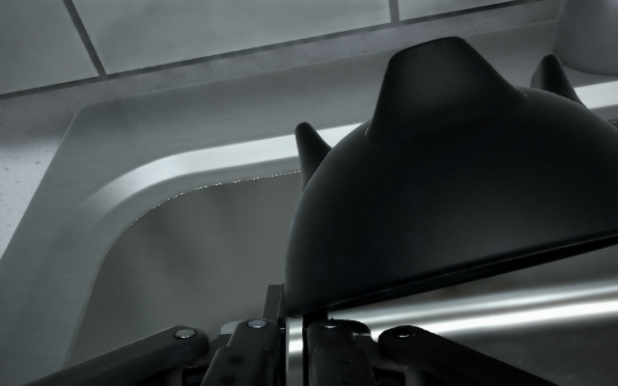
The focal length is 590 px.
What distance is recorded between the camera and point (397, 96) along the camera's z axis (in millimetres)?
159

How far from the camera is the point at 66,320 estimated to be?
25.4cm

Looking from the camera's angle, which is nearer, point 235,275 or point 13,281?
point 13,281

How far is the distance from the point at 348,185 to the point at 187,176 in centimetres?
17.6

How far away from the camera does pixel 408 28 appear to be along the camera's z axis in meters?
0.387

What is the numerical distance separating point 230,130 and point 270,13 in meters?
0.102

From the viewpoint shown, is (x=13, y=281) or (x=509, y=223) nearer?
(x=509, y=223)

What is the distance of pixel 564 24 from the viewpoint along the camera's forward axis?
0.303 metres

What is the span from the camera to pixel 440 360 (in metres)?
0.135

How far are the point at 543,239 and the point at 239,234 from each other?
8.56 inches

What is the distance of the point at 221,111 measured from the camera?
13.44 inches

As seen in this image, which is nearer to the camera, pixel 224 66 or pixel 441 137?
pixel 441 137

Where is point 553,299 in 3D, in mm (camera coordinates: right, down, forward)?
(143, 63, 347)

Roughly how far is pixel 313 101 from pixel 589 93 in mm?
142

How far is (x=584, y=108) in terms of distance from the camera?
0.535 ft

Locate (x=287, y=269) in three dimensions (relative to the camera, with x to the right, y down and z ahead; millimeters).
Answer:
(-7, 23, 177)

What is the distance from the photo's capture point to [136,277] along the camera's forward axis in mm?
303
